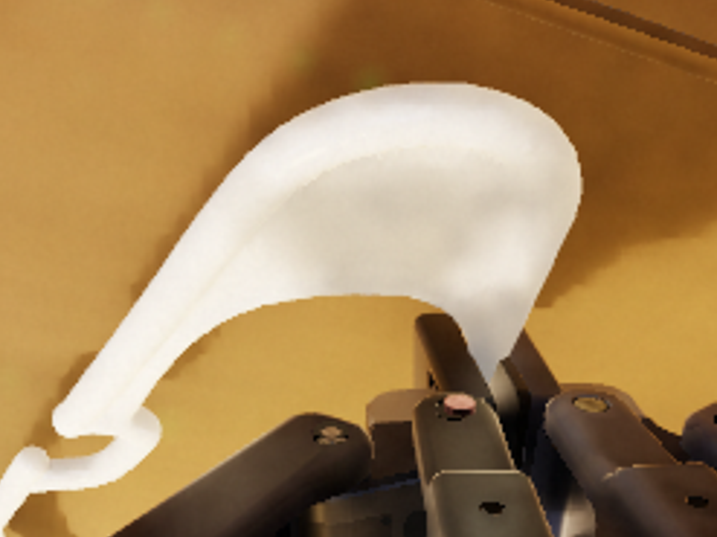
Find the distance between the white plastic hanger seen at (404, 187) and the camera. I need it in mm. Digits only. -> 110
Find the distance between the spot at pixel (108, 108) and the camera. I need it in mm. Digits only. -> 142
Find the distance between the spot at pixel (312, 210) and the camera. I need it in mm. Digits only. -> 112
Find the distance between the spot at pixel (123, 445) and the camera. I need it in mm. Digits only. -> 174
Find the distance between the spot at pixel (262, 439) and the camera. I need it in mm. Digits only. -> 118
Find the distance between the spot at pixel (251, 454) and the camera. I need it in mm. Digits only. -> 114
